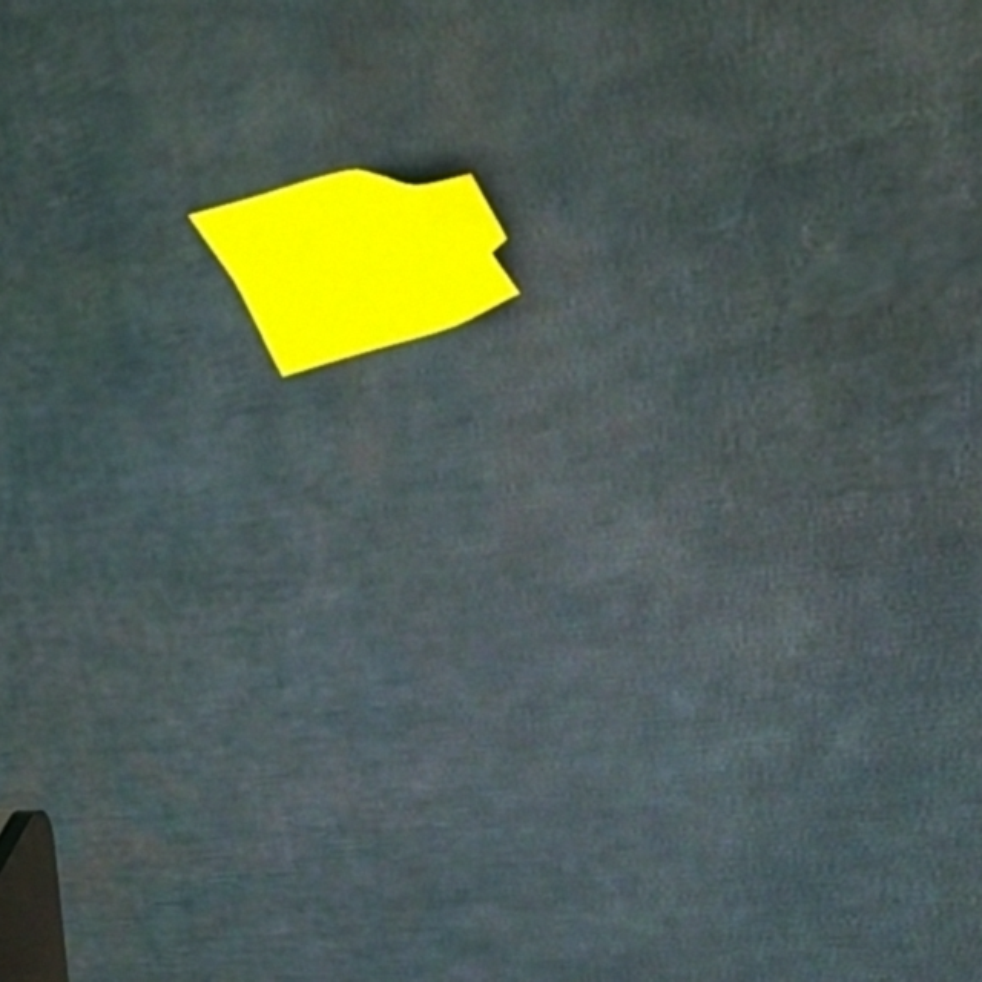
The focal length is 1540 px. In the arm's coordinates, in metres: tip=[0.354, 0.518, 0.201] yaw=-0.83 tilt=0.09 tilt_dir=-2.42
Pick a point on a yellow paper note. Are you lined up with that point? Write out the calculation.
Yellow paper note: pixel (404, 280)
Where the gripper would land: (531, 181)
Offset right in the picture ≈ -0.031 m
Offset up in the picture ≈ -0.024 m
Picture right, in the arm's axes = (cos(yaw), sin(yaw)) = (cos(-0.83), sin(-0.83)) = (0.675, -0.738)
Picture up, in the arm's axes = (-sin(yaw), cos(yaw)) = (0.738, 0.675)
Move = offset right × picture right + offset up × picture up = -0.031 × (0.675, -0.738) + (-0.024) × (0.738, 0.675) = (-0.039, 0.007) m
Target = tip + move = (0.354, 0.518) + (-0.039, 0.007) = (0.315, 0.525) m
Distance to move = √((-0.039)² + 0.007²) = 0.040 m
Lined up (within 0.02 m)? 0.040 ≥ 0.02, so no
